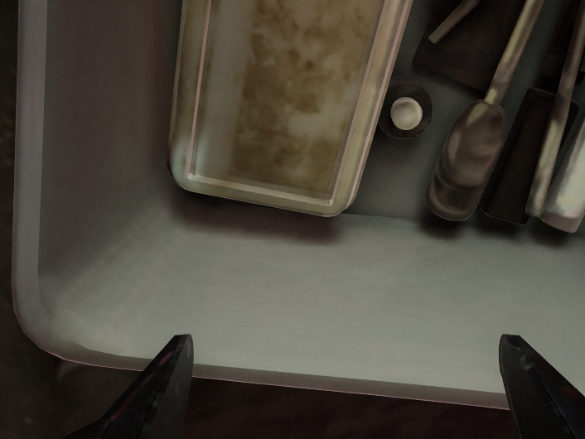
Getting the fingertips onto the thin brown stick requires moving 3.4 centimetres right, 2.9 centimetres up and 12.2 centimetres forward.
In end-effector coordinates, the vertical delta from the gripper's pointing axis to the spot at (x=191, y=115) is 1.3 centimetres up.
To bring the tool in line with the spot at (x=209, y=188), nudge it left.
In gripper coordinates, the offset from the fingertips to the spot at (x=500, y=118) is 5.4 centimetres right, 0.5 centimetres up and 11.1 centimetres forward.
Compared with the jaws, the spot at (x=191, y=115) is off to the left.
The remaining forward travel before the fingers are even with the spot at (x=191, y=115) is 8.9 centimetres.
